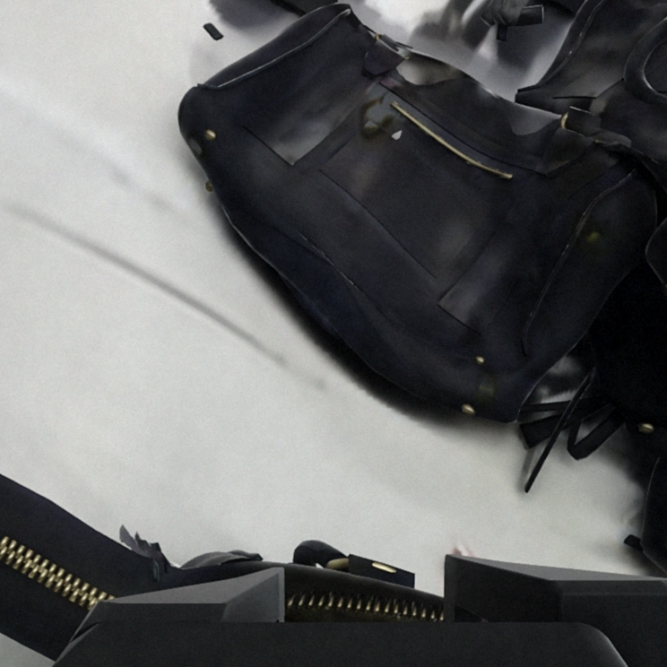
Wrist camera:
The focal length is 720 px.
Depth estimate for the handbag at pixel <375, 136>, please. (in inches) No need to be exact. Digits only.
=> 21
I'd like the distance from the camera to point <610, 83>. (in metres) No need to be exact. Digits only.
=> 0.52
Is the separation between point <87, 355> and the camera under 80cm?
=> yes
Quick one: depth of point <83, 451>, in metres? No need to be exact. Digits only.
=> 0.45
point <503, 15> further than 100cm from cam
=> no
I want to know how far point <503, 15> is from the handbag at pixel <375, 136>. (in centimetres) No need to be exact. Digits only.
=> 14
